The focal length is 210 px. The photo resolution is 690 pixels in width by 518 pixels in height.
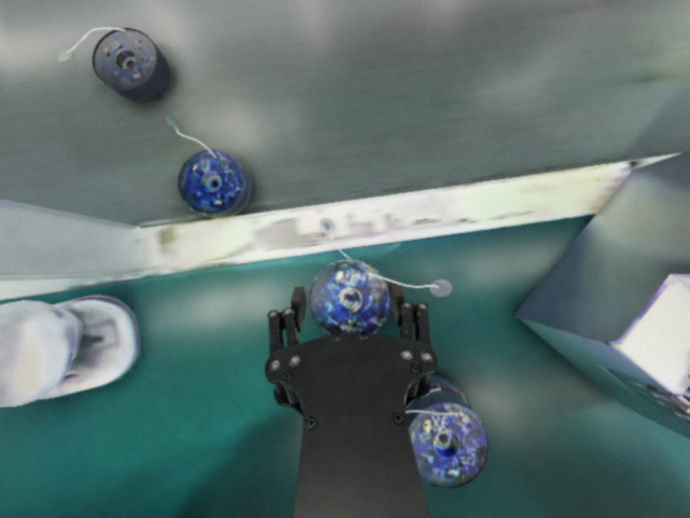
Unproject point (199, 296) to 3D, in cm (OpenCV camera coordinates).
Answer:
(-14.4, 3.7, 20.9)

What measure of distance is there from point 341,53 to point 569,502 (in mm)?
507

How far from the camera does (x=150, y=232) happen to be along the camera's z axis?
21.0 centimetres

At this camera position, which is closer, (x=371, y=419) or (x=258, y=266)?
(x=371, y=419)

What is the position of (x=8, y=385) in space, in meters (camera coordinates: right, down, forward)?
(-0.252, 0.095, 0.157)

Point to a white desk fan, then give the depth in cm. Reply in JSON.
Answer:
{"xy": [33, 351], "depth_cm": 16.2}

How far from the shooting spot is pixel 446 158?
0.742 ft

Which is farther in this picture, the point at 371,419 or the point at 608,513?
the point at 608,513

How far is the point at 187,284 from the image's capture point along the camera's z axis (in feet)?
0.687

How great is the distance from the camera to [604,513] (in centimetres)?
19.9

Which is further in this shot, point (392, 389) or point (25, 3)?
point (25, 3)

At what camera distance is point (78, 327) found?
193 millimetres

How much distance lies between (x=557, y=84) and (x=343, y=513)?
0.393 m

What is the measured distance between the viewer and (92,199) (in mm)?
224

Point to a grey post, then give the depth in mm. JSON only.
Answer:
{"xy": [52, 254], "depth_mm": 143}

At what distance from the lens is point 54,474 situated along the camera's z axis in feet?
0.659

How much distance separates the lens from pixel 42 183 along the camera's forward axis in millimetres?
225

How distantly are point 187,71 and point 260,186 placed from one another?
15.2cm

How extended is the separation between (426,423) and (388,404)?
0.350 feet
